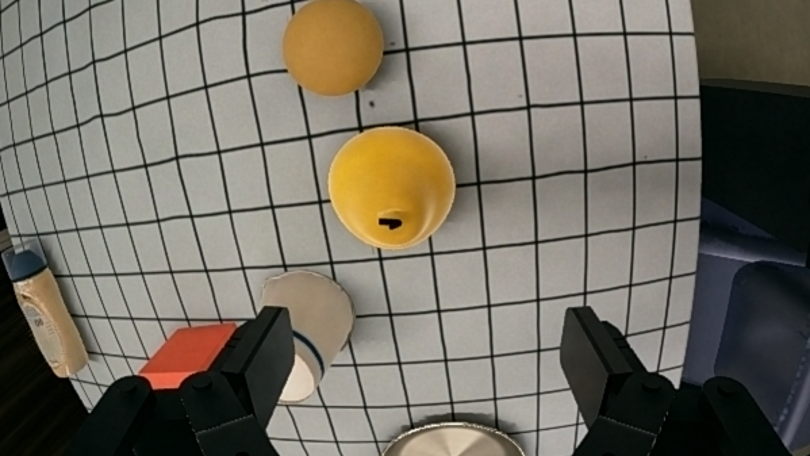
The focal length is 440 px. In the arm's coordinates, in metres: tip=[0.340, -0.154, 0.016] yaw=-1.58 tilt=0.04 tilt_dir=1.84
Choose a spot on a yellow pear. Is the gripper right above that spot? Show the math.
Yellow pear: pixel (411, 200)
Going straight down, the gripper lands at: (436, 214)
Gap right in the picture ≈ -0.012 m
Gap up in the picture ≈ 0.016 m
Picture right, in the arm's axes = (cos(yaw), sin(yaw)) = (cos(-1.58), sin(-1.58)) = (-0.009, -1.000)
Picture up, in the arm's axes = (-sin(yaw), cos(yaw)) = (1.000, -0.009)
Move = gap right × picture right + gap up × picture up = -0.012 × (-0.009, -1.000) + 0.016 × (1.000, -0.009) = (0.016, 0.012) m
New position = tip + move = (0.340, -0.154) + (0.016, 0.012) = (0.356, -0.142) m
Distance to move = √(0.016² + 0.012²) = 0.02000 m
Lined up (within 0.02 m)? 0.02000 ≥ 0.02, so no
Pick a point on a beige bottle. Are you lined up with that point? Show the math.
Beige bottle: pixel (38, 307)
Going straight down, the gripper lands at: (436, 214)
Gap right in the picture ≈ -0.385 m
Gap up in the picture ≈ -0.111 m
Picture right, in the arm's axes = (cos(yaw), sin(yaw)) = (cos(-1.58), sin(-1.58)) = (-0.009, -1.000)
Picture up, in the arm's axes = (-sin(yaw), cos(yaw)) = (1.000, -0.009)
Move = gap right × picture right + gap up × picture up = -0.385 × (-0.009, -1.000) + (-0.111) × (1.000, -0.009) = (-0.108, 0.386) m
New position = tip + move = (0.340, -0.154) + (-0.108, 0.386) = (0.232, 0.232) m
Distance to move = √((-0.108)² + 0.386²) = 0.401 m
Lined up (within 0.02 m)? 0.401 ≥ 0.02, so no
